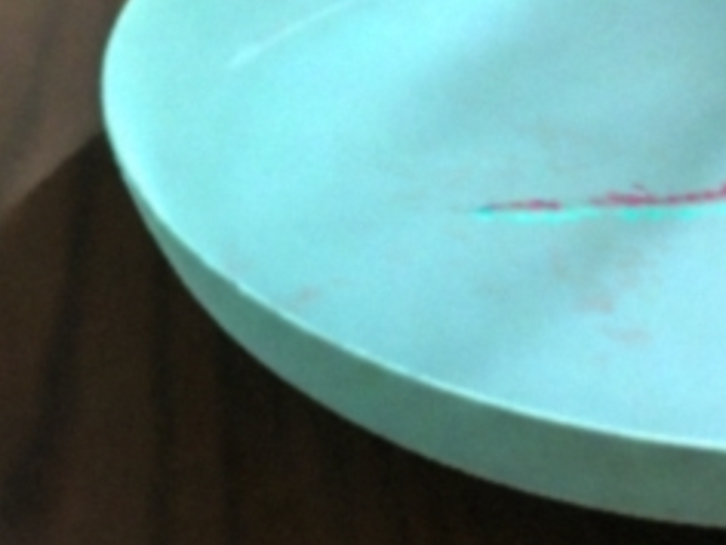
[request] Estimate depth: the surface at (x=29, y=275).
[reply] 367 mm.
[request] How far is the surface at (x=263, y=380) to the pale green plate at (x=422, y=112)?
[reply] 51 mm.
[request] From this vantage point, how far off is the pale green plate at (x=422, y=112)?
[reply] 346 mm.
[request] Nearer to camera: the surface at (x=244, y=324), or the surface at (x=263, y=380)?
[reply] The surface at (x=244, y=324).
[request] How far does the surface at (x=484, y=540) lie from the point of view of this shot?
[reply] 308 mm.
